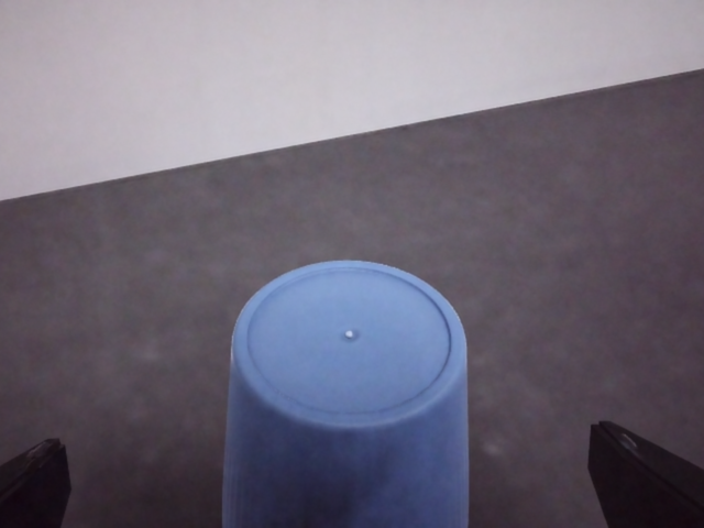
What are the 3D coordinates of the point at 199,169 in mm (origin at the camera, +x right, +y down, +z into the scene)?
(-106, -65, 500)

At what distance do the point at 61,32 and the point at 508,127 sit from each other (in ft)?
1.042

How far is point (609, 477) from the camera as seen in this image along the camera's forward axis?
11.9 centimetres

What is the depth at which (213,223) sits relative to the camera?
454 mm

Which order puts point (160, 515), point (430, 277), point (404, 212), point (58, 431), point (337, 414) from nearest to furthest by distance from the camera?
1. point (337, 414)
2. point (160, 515)
3. point (58, 431)
4. point (430, 277)
5. point (404, 212)

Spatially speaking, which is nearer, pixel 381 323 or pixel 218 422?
pixel 381 323

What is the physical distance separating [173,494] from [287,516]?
0.497 feet

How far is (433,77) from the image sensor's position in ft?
1.796

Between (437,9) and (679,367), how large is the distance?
0.962 feet

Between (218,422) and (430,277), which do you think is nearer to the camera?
(218,422)

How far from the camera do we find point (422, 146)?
20.72 inches

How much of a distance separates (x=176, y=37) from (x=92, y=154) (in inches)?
3.84

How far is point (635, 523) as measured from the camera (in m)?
0.111

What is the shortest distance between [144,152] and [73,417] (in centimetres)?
21.7

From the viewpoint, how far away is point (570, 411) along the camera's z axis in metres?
0.346

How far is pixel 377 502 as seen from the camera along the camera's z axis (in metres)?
0.169

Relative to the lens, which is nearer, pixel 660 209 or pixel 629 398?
pixel 629 398

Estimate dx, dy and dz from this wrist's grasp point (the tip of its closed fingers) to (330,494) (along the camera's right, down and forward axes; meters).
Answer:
(-0.002, 0.019, 0.040)

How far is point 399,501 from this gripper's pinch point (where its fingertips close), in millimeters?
52

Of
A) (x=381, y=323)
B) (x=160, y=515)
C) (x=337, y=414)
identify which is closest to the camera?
(x=337, y=414)

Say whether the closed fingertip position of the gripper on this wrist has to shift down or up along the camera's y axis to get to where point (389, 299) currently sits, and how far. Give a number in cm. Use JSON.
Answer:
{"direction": "up", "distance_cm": 2.5}

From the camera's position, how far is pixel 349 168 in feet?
1.652

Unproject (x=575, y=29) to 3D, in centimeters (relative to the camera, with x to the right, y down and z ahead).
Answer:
(17.4, -18.3, 56.9)

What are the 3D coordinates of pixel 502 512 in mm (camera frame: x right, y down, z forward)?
(63, 104, 305)

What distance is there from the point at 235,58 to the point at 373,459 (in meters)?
0.376

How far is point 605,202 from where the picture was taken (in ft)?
1.564

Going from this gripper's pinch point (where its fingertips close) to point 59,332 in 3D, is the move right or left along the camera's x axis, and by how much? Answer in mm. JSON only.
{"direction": "left", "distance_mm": 152}
